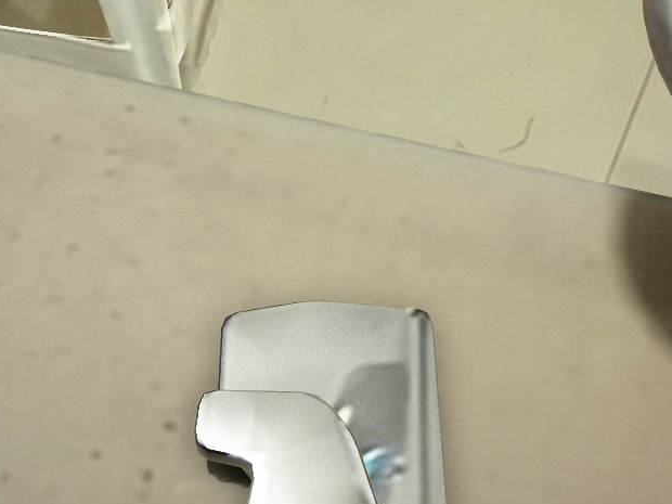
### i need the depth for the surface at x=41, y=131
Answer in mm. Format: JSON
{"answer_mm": 236}

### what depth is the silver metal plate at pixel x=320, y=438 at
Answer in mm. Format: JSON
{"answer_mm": 191}

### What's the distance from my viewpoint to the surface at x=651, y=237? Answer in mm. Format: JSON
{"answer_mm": 227}

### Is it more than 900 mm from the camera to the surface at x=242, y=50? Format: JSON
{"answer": true}

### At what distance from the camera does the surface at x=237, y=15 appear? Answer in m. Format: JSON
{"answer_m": 1.356}

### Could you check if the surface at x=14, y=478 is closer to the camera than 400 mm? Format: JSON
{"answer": true}

